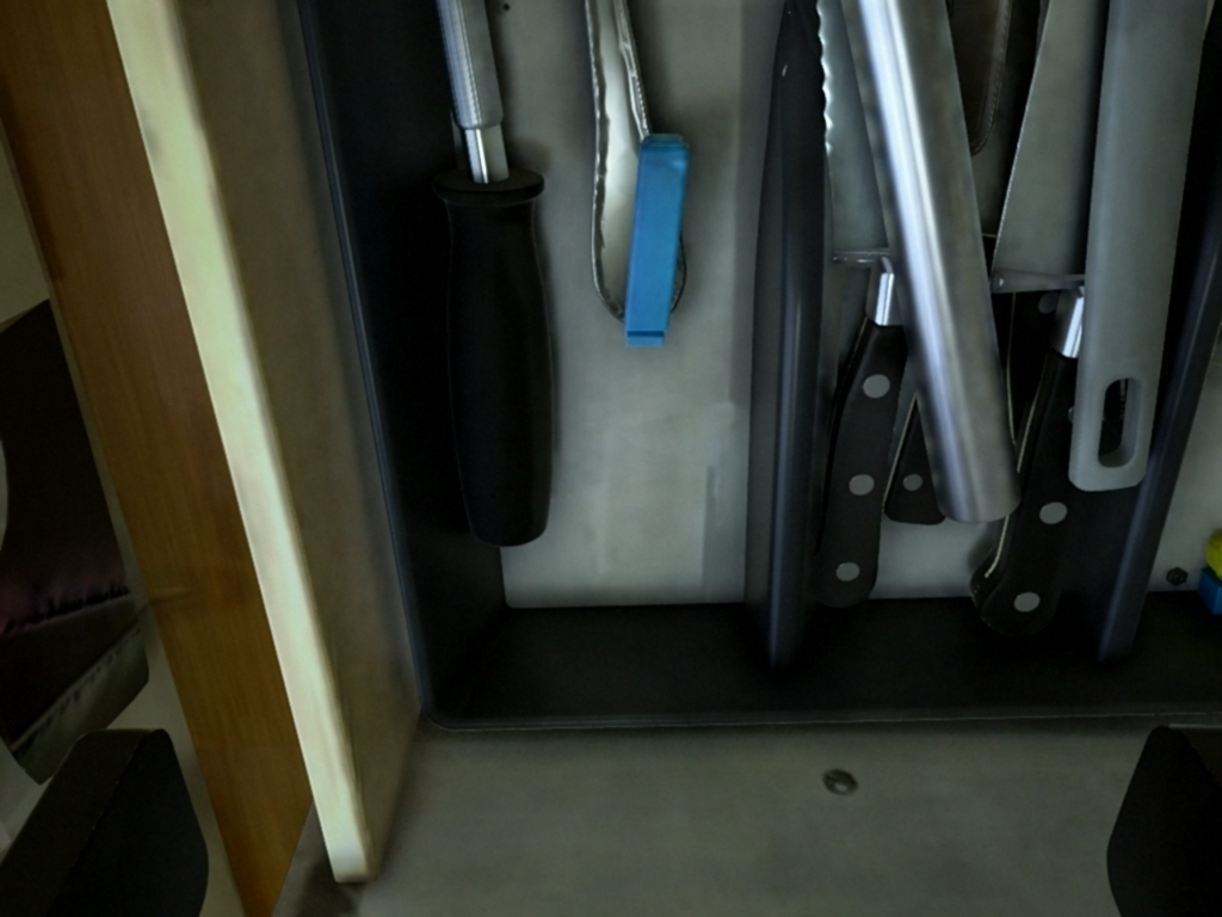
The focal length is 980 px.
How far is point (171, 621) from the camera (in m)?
1.248
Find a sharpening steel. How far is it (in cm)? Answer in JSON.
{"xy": [513, 389], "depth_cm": 26.9}
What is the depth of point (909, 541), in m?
0.322
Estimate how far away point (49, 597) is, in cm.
100.7
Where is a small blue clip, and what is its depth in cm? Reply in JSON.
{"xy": [647, 247], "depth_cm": 25.8}
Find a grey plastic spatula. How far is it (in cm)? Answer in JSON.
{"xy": [1164, 50], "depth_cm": 21.9}
